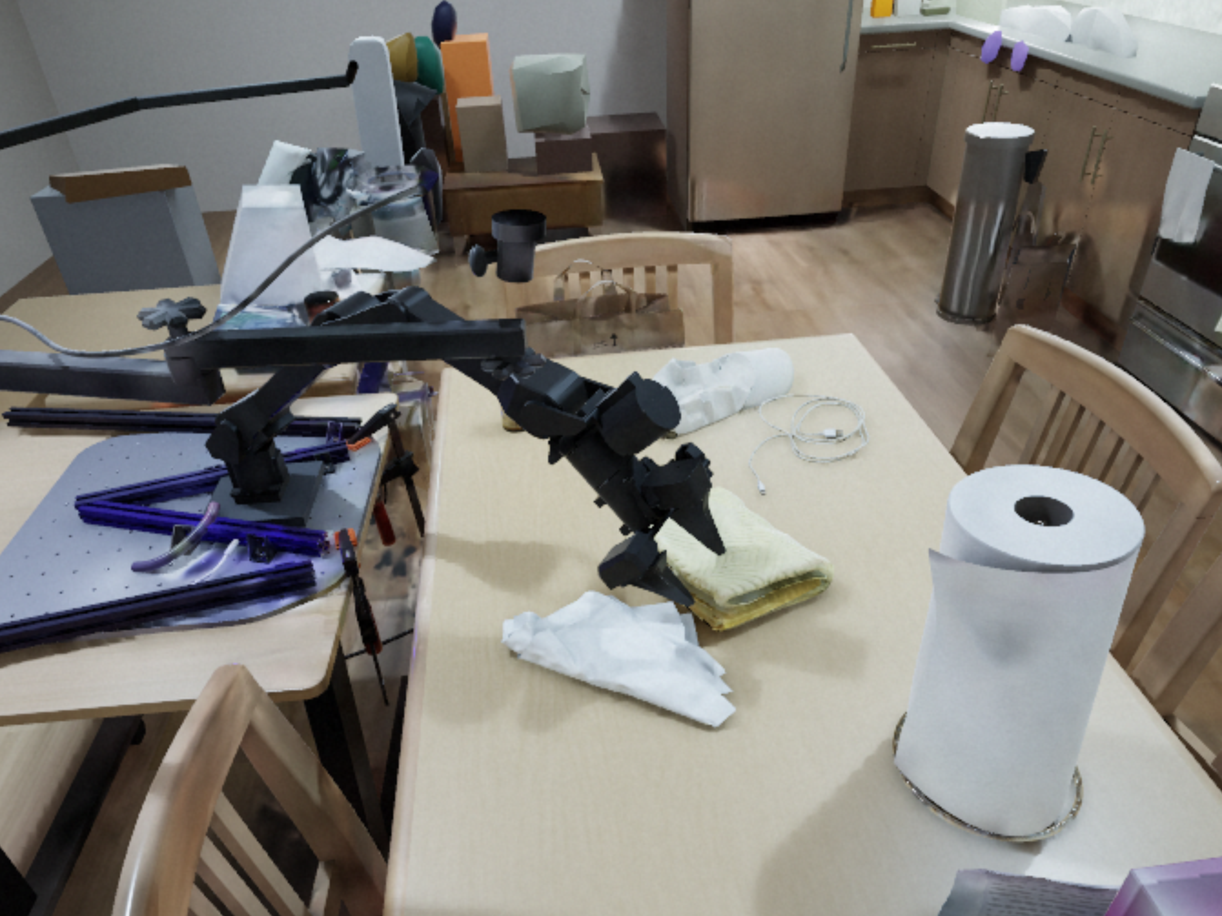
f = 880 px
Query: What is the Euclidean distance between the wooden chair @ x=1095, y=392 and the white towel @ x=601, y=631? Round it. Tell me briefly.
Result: Going straight from the wooden chair @ x=1095, y=392 to the white towel @ x=601, y=631 covers 32 inches.
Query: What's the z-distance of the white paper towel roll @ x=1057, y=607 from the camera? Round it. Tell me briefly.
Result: From the lens, the white paper towel roll @ x=1057, y=607 is about 25 inches away.
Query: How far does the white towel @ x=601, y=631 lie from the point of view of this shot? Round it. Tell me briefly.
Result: The white towel @ x=601, y=631 appears at a camera distance of 39 inches.
